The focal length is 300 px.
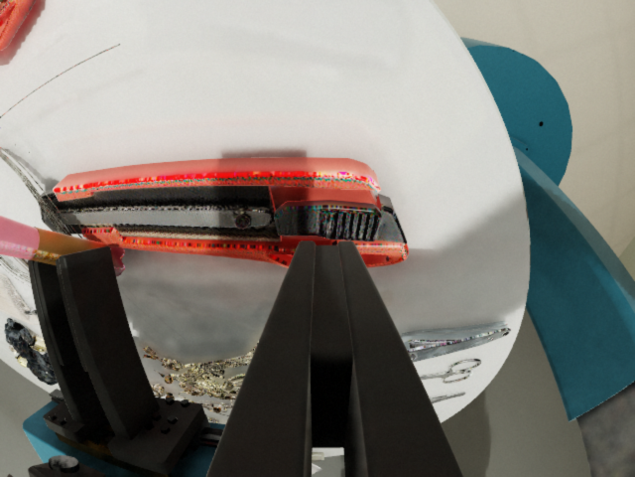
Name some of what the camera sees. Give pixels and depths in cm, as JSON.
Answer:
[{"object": "large red utility knife", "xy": [166, 206], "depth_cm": 9.2}]

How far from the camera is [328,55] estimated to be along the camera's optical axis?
7.1cm

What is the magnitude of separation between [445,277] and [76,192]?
16.0 centimetres

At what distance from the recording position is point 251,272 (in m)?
0.127

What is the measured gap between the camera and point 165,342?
17.9 centimetres

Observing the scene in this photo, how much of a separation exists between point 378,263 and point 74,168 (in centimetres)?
12.7

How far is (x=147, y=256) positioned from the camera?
123 millimetres

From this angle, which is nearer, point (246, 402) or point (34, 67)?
point (246, 402)

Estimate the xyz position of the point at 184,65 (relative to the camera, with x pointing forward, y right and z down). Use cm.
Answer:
(7.1, -3.9, -5.1)

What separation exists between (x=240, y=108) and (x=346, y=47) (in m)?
0.036

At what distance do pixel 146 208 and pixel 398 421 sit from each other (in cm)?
10.1

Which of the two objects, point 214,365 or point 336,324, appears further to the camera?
point 214,365

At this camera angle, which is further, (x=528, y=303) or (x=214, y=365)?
(x=528, y=303)

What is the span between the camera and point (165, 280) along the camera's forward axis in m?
0.133

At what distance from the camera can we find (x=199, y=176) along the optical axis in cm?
8.3

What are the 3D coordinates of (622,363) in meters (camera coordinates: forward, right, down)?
(0.179, 0.331, 0.135)

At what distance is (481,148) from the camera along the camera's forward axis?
0.087m

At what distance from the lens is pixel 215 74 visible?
0.074 metres
